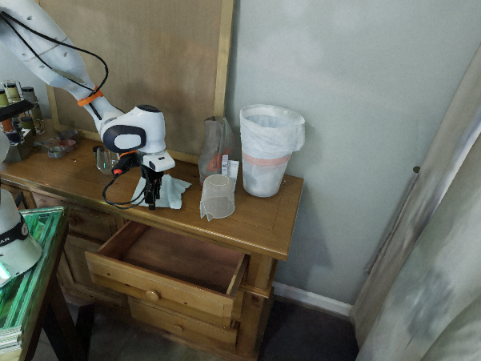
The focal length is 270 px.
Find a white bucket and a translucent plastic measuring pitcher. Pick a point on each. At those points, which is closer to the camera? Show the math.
White bucket: pixel (266, 187), depth ≈ 108.8 cm
Translucent plastic measuring pitcher: pixel (224, 198), depth ≈ 95.2 cm
Comparison: 95.2 < 108.8
Closer to the camera: translucent plastic measuring pitcher
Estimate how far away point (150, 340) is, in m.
1.409
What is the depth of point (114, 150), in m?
0.764
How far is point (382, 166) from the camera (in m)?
1.182
